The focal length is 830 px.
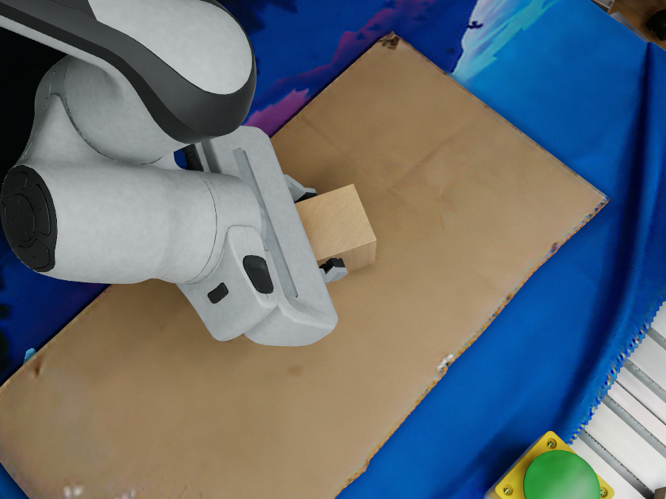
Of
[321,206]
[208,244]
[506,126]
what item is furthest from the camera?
[506,126]

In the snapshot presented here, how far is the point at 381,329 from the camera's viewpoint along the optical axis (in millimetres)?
783

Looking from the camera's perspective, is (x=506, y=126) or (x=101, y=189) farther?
(x=506, y=126)

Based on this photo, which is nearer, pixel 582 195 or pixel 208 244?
pixel 208 244

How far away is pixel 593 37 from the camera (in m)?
0.91

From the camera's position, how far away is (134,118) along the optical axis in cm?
54.1

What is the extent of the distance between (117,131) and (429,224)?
14.19 inches

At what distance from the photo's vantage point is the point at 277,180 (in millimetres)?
725

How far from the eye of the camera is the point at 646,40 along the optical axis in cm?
100.4

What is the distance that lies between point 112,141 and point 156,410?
0.29m

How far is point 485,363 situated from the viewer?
2.555ft

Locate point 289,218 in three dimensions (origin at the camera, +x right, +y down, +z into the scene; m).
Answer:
(-0.037, -0.026, 0.710)

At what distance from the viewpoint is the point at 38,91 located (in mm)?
601

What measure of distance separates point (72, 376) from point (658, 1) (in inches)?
61.67

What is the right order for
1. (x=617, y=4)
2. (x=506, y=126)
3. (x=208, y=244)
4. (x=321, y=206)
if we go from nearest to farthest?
(x=208, y=244)
(x=321, y=206)
(x=506, y=126)
(x=617, y=4)

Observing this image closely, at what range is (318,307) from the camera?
67.7cm

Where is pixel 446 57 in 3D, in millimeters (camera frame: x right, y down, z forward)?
(123, -208, 900)

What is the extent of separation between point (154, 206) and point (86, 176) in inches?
2.01

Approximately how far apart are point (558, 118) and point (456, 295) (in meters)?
0.23

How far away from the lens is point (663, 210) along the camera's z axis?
81.7 cm

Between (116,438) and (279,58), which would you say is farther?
(279,58)

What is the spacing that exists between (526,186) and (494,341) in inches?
6.40

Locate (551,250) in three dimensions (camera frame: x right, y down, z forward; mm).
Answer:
(212, 1, 809)
